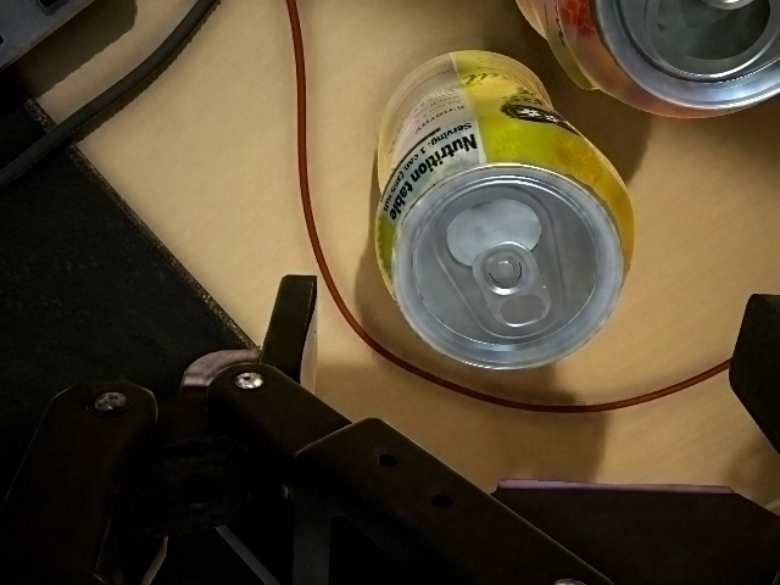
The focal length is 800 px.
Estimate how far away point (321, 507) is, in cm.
9.6
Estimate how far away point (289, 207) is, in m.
0.306
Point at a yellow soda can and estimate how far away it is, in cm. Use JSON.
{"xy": [488, 184], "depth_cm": 18.1}
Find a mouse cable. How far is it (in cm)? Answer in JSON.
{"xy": [312, 234], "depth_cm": 30.7}
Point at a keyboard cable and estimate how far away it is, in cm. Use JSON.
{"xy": [143, 72], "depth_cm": 27.6}
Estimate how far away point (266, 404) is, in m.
0.110
